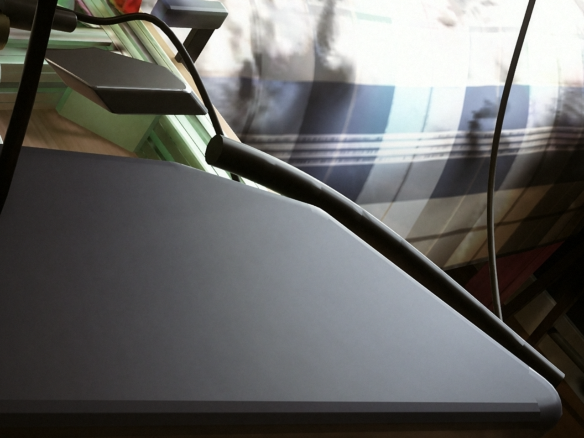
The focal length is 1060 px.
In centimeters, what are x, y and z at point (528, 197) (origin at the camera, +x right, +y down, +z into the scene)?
(34.9, -3.1, 156.7)

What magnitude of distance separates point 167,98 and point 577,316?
1.709 metres

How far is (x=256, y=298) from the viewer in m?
0.506

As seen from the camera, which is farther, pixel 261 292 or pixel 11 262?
pixel 261 292

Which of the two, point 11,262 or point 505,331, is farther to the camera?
point 505,331

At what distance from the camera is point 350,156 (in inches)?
46.97

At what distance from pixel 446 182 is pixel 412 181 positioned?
77mm

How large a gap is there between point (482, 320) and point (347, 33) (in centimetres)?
50.7

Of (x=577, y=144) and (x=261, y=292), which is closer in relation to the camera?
(x=261, y=292)

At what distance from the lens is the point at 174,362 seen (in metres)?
0.447

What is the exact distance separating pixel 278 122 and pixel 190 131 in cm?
39.9

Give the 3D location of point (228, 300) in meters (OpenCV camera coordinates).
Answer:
(-0.029, 0.038, 0.494)

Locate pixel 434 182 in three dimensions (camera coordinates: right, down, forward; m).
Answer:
(0.182, -0.046, 1.357)

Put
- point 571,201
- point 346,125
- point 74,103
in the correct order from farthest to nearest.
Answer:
point 571,201 → point 346,125 → point 74,103

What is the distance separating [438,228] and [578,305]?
2.552 feet

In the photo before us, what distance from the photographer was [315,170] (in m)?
1.160

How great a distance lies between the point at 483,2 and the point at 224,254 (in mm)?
934

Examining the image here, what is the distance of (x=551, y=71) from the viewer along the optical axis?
147.1 cm

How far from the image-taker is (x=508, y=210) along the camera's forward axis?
155.3cm

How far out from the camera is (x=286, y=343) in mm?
495

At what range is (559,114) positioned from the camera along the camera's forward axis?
4.916 feet

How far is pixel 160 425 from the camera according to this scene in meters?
0.425

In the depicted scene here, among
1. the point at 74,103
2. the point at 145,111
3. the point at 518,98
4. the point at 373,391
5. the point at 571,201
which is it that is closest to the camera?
the point at 373,391
